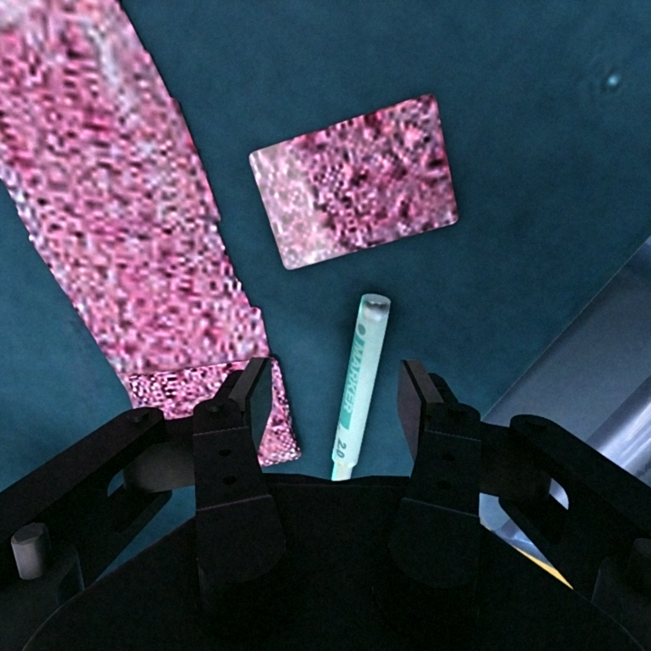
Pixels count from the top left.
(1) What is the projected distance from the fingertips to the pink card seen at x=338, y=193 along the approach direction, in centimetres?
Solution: Around 6.5 cm.
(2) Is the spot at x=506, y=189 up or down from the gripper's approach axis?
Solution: Up.
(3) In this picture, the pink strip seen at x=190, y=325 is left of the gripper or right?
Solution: Left.
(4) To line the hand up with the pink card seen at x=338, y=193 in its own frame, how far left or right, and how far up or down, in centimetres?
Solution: 0.1 cm right / 6.9 cm up.
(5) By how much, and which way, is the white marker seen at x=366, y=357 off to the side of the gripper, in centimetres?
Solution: 1.6 cm right.
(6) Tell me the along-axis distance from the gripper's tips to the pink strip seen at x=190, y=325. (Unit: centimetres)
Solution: Around 7.4 cm.
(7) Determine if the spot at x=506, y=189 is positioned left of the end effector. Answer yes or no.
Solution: No.
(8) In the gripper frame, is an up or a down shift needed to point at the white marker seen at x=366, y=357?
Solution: Down.
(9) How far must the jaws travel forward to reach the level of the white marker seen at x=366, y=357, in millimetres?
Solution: Around 61 mm.
